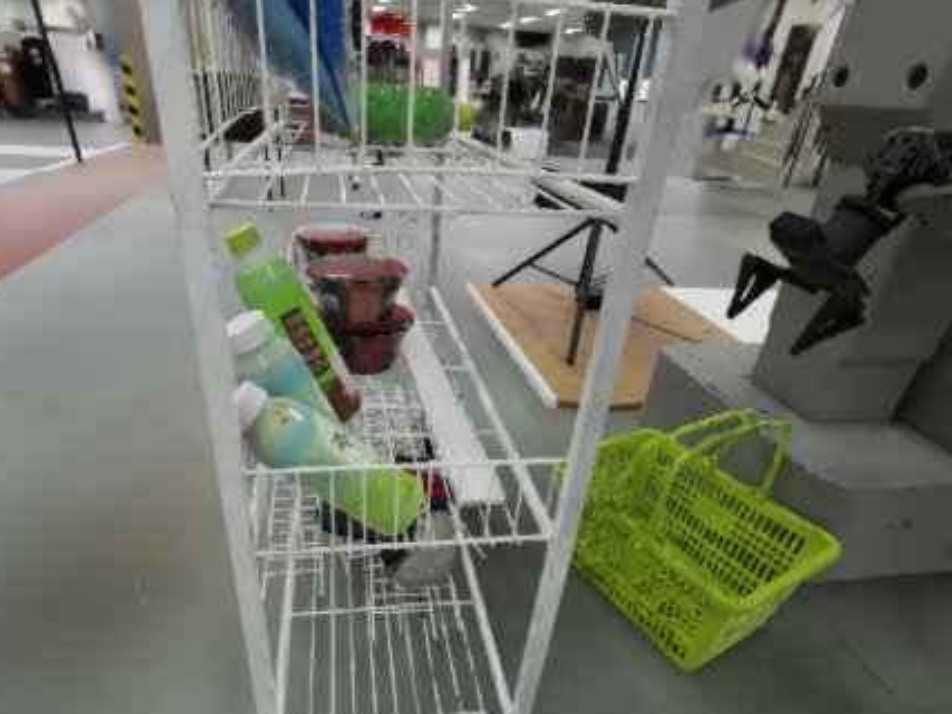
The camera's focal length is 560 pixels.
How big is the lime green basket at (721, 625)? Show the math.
Real size ≈ 35.7 cm
Edges: (609, 597), (789, 439)
Size in the image = √((789 - 609)² + (597 - 439)²) = 240 px
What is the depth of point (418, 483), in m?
0.458
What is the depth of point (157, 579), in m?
0.888
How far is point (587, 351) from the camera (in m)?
1.715
